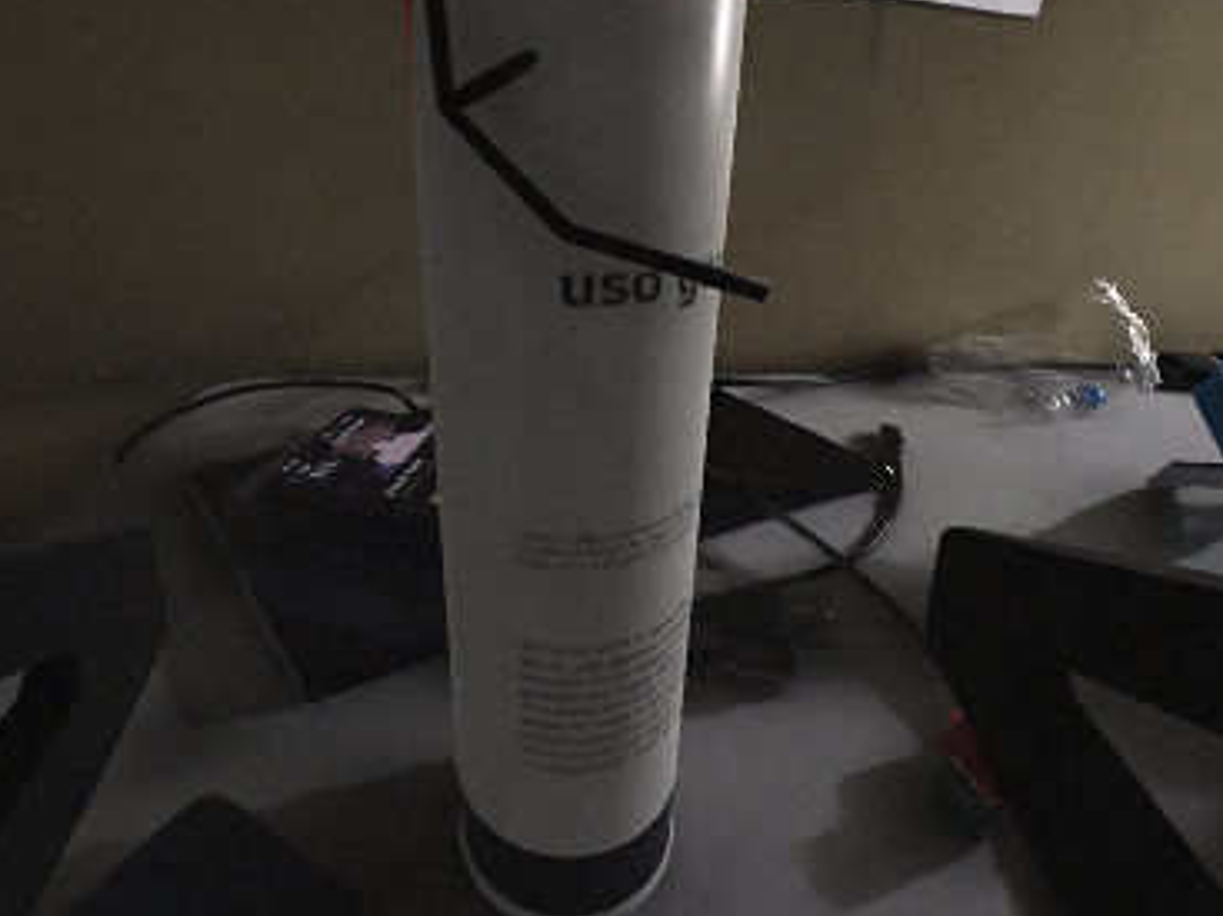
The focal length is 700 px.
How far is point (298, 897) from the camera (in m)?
0.135
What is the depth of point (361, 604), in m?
0.240
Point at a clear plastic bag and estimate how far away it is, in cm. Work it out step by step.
Pixel: (1078, 364)
Edges: (975, 396), (1144, 326)
Size in the image = √((1144 - 975)² + (396 - 326)²) = 183 px
True size ≈ 10.9 cm
Depth = focal length · true size / size in the image = 700 · 10.9 / 183 = 41.7 cm
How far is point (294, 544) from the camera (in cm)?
27.2
